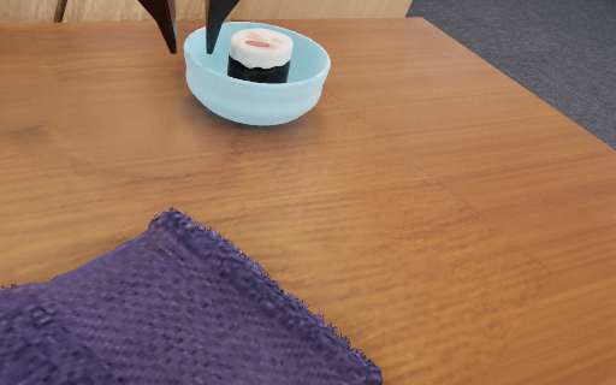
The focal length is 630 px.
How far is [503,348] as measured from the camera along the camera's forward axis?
8.83 inches

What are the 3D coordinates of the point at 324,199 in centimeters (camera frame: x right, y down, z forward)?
(0.7, 0.3, 27.9)

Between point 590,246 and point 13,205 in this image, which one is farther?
point 590,246

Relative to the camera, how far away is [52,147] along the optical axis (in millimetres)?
274

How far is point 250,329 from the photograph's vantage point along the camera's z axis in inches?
7.46

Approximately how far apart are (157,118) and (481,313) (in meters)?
0.18

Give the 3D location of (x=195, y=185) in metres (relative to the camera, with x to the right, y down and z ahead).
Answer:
(-0.048, -0.003, 0.270)

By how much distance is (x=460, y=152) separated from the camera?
33.5cm

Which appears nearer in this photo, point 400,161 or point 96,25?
point 400,161

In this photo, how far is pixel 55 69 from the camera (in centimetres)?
33.1

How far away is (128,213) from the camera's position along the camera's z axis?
0.812 feet

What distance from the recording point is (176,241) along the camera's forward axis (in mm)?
217

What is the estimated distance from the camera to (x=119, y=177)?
0.871 feet

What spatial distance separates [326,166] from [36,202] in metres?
0.13

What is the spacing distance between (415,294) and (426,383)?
41mm

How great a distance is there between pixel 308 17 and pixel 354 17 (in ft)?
0.13

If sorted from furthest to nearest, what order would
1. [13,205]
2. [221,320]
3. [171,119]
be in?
[171,119]
[13,205]
[221,320]

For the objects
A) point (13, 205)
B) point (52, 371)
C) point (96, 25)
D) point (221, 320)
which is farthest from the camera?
point (96, 25)

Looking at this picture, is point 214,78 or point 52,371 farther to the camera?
point 214,78

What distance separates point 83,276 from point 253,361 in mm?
62

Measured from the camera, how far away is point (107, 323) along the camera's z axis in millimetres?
182

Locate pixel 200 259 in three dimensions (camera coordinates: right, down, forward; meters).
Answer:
(-0.036, 0.023, 0.211)

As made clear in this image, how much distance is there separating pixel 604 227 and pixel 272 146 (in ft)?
0.54
